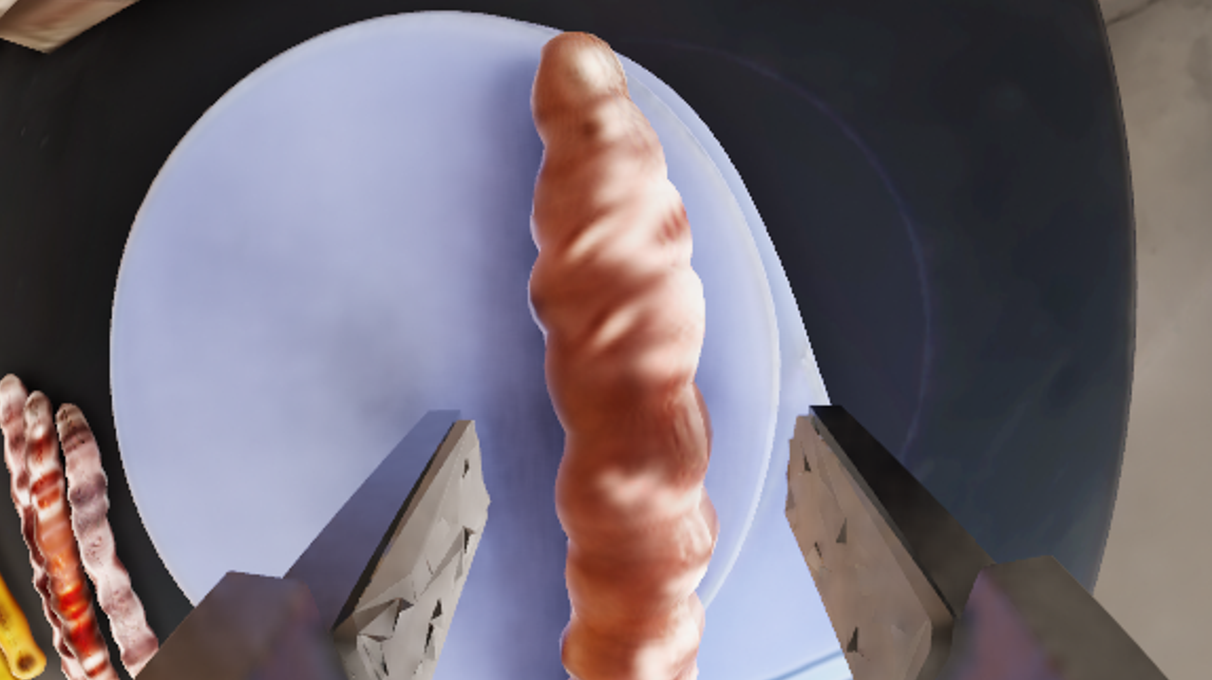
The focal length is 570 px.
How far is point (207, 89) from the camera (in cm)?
11.5
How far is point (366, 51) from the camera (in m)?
0.077
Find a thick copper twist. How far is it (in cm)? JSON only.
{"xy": [594, 218], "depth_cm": 6.4}
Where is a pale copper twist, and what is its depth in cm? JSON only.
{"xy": [93, 493], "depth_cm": 12.9}
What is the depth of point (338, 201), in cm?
8.2
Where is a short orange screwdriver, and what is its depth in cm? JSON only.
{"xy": [22, 662], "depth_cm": 13.8}
